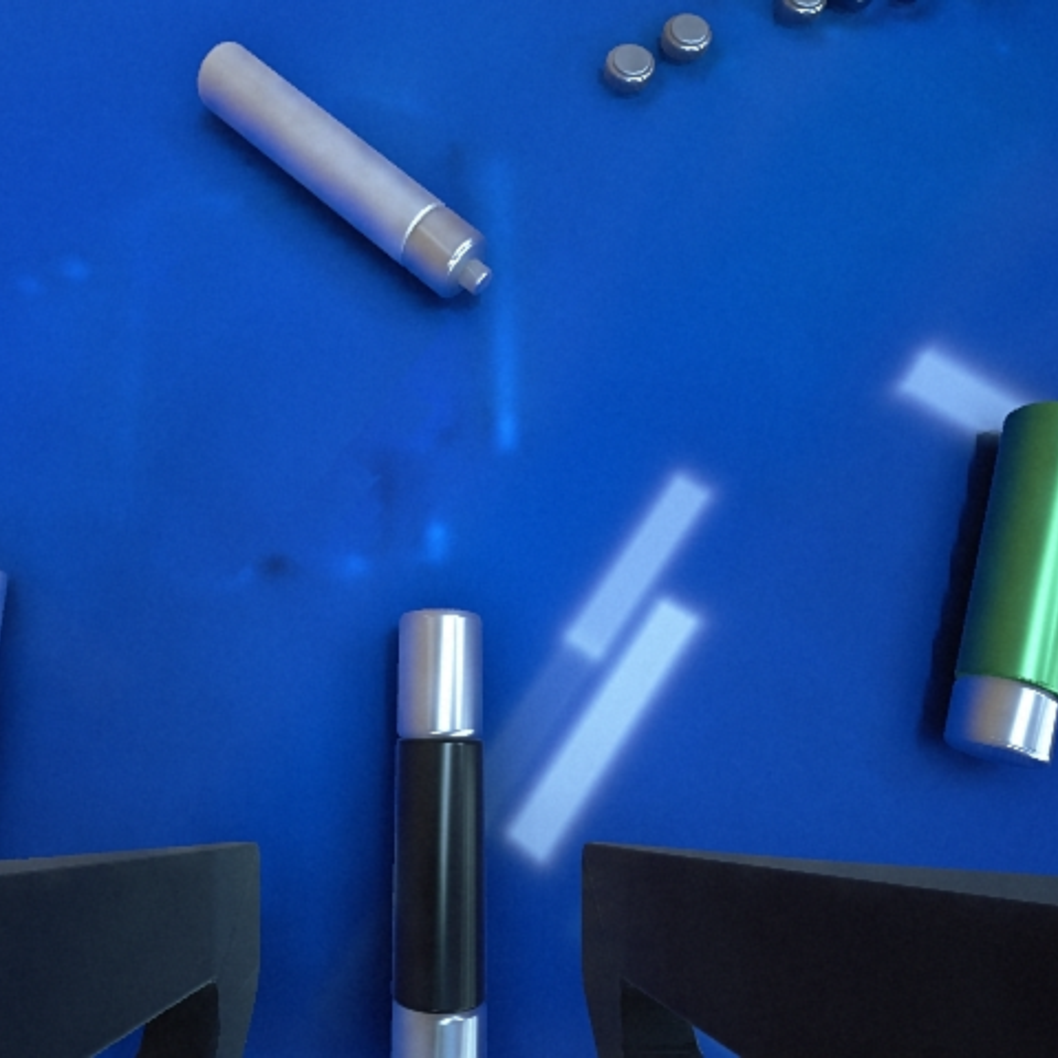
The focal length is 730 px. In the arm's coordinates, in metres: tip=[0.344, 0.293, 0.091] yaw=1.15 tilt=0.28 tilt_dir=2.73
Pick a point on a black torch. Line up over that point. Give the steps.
Black torch: pixel (448, 719)
Where the gripper would land: (422, 871)
Offset right in the image ~ 0.004 m
Offset up in the image ~ 0.019 m
Image right, in the arm's axes = (cos(yaw), sin(yaw)) = (cos(1.15), sin(1.15)) = (0.408, 0.913)
Image up, in the arm's axes = (-sin(yaw), cos(yaw)) = (-0.913, 0.408)
Move = offset right * image right + offset up * image up = 0.004 * (0.408, 0.913) + 0.019 * (-0.913, 0.408) = (-0.016, 0.011) m
Target = tip + move = (0.344, 0.293) + (-0.016, 0.011) = (0.328, 0.304) m
Distance to move = sqrt((-0.016)**2 + 0.011**2) = 0.019 m
Already lined up (within 0.02 m)? 0.019 < 0.02, so yes
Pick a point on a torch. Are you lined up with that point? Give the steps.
Torch: pixel (254, 87)
Where the gripper would land: (422, 871)
Offset right in the image ~ -0.030 m
Offset up in the image ~ 0.129 m
Image right, in the arm's axes = (cos(yaw), sin(yaw)) = (cos(1.15), sin(1.15)) = (0.408, 0.913)
Image up, in the arm's axes = (-sin(yaw), cos(yaw)) = (-0.913, 0.408)
Move = offset right * image right + offset up * image up = -0.030 * (0.408, 0.913) + 0.129 * (-0.913, 0.408) = (-0.130, 0.025) m
Target = tip + move = (0.344, 0.293) + (-0.130, 0.025) = (0.214, 0.318) m
Distance to move = sqrt((-0.130)**2 + 0.025**2) = 0.132 m
Lined up (within 0.02 m)? 0.132 >= 0.02, so no
